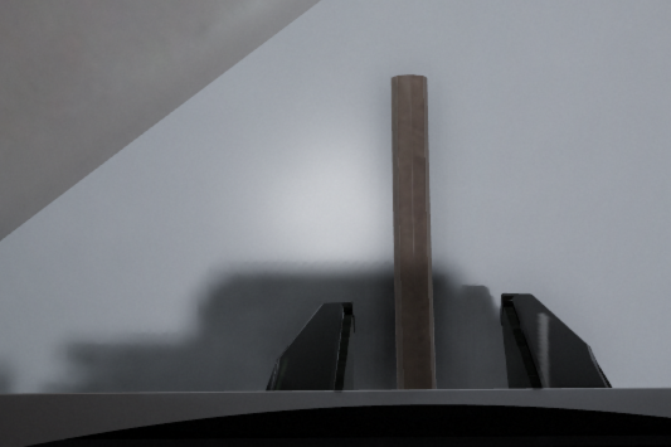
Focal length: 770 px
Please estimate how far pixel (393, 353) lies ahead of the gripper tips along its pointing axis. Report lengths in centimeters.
Still 1.5 cm.
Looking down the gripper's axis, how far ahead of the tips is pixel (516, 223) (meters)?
0.033 m from the fingertips.
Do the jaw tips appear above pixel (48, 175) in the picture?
No.
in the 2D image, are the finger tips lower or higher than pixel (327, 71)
The finger tips are lower in the 2D image.
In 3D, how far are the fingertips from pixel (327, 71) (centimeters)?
The fingertips are 5.5 cm from pixel (327, 71).
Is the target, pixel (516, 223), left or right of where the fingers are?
right
